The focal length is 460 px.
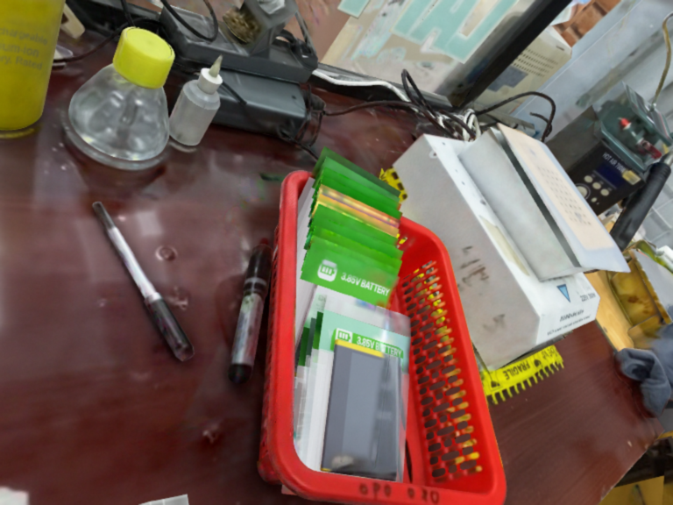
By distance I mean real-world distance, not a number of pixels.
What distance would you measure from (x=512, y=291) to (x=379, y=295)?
0.536 feet

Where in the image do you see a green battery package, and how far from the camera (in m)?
[332,238], 0.390 m

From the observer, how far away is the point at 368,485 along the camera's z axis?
28.1 centimetres

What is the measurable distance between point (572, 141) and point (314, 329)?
76.0 cm

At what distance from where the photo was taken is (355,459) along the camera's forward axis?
12.50 inches

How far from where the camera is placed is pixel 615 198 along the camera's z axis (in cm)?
83.0

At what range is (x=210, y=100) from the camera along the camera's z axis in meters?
0.420

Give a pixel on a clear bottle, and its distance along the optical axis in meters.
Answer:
[131, 129], 0.381 meters

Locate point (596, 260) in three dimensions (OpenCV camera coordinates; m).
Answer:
(0.261, 0.008, 0.463)

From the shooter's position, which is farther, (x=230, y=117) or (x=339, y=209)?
(x=230, y=117)

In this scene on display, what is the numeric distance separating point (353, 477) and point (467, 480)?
132mm

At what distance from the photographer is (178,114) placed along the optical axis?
0.428 meters

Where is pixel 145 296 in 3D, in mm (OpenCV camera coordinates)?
(-139, 32, 334)

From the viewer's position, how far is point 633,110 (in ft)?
2.546

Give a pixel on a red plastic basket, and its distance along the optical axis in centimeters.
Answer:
[290, 470], 25.8 centimeters

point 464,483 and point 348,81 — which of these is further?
point 348,81

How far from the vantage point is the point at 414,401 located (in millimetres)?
431

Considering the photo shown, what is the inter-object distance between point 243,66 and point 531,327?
41.2 cm

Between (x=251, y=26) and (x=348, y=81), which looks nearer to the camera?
(x=251, y=26)

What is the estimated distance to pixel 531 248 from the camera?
497 millimetres
